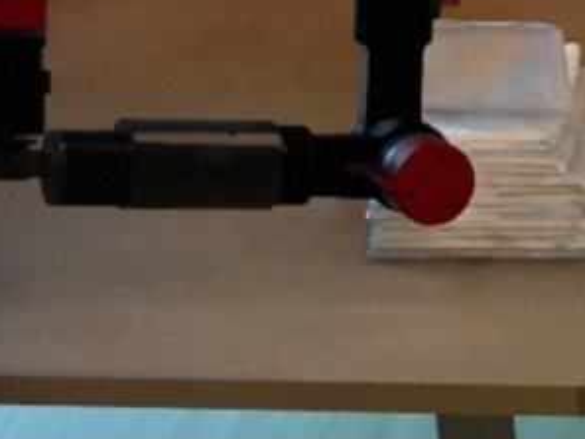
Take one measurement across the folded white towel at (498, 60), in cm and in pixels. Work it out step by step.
Real size ~ 7.7 cm
Opposite edges: (496, 112), (500, 21)
Size in the image = sqrt((500 - 496)**2 + (112 - 21)**2) = 91 px
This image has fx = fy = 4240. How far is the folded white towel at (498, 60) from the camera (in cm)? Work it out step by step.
Distance from the camera = focal length * real size / size in the image = 4240 * 7.7 / 91 = 358.8 cm
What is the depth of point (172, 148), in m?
3.051
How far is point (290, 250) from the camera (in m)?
3.463
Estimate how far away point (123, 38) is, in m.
3.965
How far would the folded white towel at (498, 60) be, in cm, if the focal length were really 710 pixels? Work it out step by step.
Distance from the camera = focal length * real size / size in the image = 710 * 7.7 / 91 = 60.1 cm
